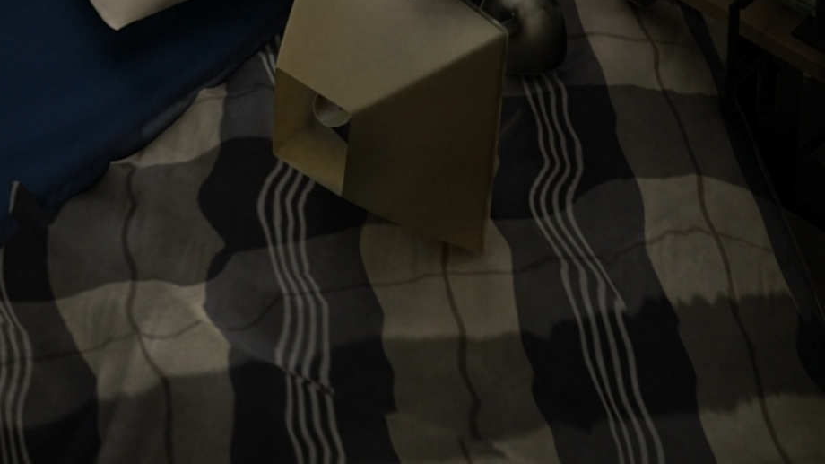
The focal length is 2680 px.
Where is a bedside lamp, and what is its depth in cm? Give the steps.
Position in the image: (343, 39)
Edges: (286, 28), (500, 116)
Size in pixels = sqrt((500 - 286)^2 + (116 - 28)^2) = 231 px
True size: about 24.8 cm
Depth = focal length * true size / size in pixels = 2680 * 24.8 / 231 = 287.7 cm
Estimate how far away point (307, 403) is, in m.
2.847
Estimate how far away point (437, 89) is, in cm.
280.8
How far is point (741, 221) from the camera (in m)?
3.046
